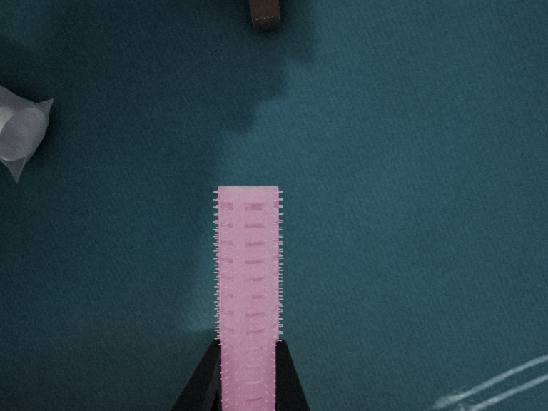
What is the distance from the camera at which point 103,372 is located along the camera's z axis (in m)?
0.23

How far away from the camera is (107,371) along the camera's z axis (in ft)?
0.74

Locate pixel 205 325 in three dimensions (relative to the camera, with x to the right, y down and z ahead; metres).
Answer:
(-0.044, 0.077, 0.222)

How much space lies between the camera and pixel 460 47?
0.660 ft

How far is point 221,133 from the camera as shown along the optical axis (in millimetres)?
210

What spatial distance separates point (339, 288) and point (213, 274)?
80 mm

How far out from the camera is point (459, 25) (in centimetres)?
20.0

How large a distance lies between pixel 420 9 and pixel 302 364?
229 mm

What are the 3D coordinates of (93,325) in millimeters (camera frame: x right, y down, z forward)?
(-117, 78, 223)

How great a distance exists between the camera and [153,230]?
216mm

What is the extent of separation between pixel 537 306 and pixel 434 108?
0.463 feet

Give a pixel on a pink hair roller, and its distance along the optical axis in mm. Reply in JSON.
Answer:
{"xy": [247, 277], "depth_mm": 107}

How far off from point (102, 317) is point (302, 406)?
181mm

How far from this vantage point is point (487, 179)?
0.685ft

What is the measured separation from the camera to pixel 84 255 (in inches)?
8.59
